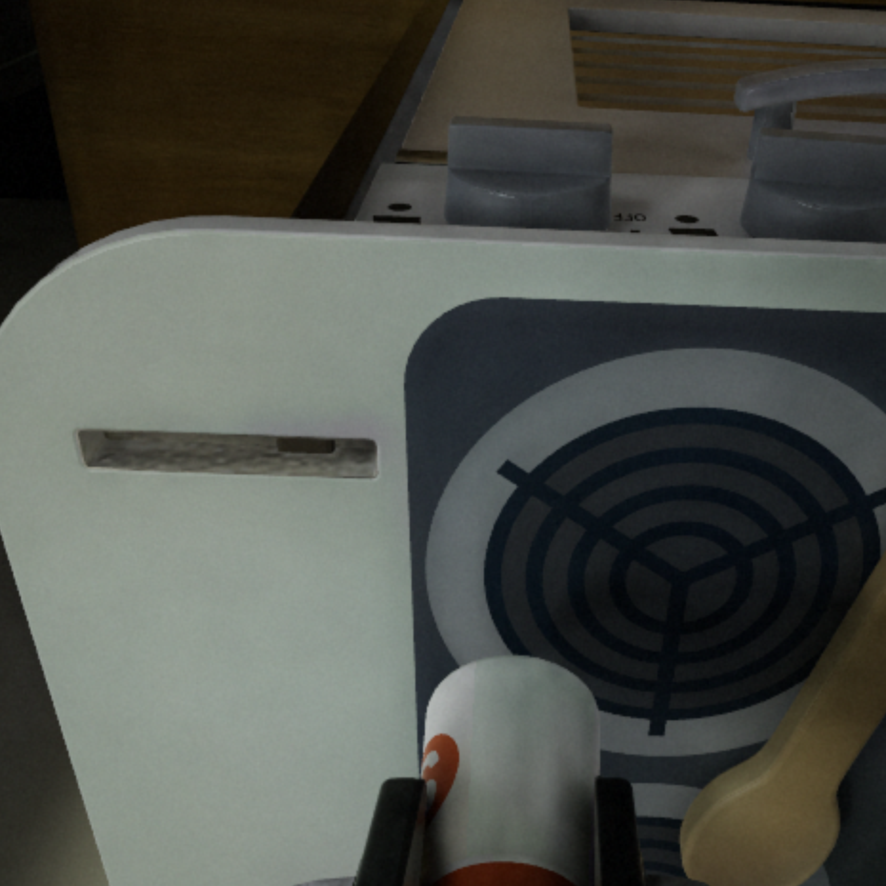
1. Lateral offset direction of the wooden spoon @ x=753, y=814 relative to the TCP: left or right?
right
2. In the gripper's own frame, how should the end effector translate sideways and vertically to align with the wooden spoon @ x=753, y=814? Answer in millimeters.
right by 60, then down by 45
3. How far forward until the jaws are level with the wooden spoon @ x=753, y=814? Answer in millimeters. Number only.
79
